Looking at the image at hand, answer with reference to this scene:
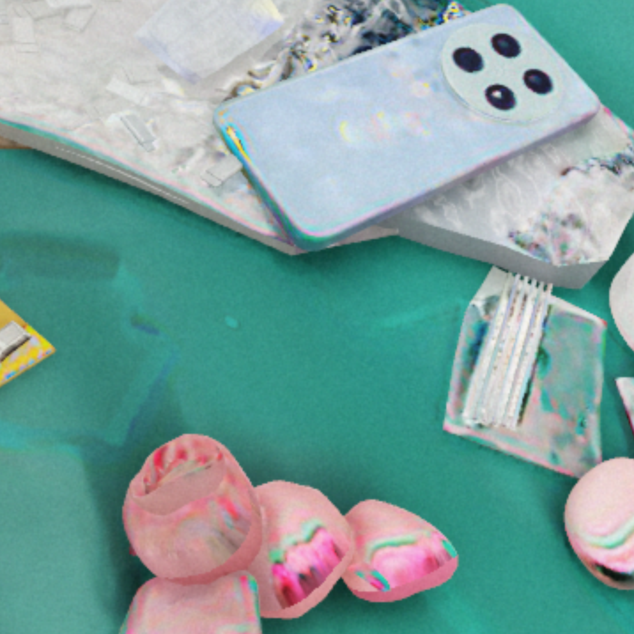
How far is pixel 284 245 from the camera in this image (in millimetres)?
345

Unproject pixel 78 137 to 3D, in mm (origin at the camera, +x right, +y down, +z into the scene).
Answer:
(-84, -64, 338)

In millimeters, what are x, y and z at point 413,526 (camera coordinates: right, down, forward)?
(30, 65, 264)

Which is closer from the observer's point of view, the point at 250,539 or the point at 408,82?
the point at 250,539

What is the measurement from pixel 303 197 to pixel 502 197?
92 mm

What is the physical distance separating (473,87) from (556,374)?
0.426 feet

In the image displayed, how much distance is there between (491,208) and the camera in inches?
14.67

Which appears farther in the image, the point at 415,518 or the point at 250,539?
the point at 415,518

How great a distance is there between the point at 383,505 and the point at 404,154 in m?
0.150

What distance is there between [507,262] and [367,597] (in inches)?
6.69

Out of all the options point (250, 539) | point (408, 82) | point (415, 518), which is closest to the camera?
point (250, 539)

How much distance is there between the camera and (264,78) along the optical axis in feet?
1.269

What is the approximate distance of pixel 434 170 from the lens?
0.354 metres

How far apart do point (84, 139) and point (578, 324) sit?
213mm

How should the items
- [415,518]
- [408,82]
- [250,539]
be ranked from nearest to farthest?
[250,539]
[415,518]
[408,82]

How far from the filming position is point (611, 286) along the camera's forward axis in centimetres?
39.2

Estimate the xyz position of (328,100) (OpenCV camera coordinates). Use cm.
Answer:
(0.6, -8.8, 36.7)

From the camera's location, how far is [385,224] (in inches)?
14.44

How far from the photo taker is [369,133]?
360mm

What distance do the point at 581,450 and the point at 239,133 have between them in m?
0.184

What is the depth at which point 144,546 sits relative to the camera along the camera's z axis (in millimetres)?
247

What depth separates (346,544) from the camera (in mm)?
260
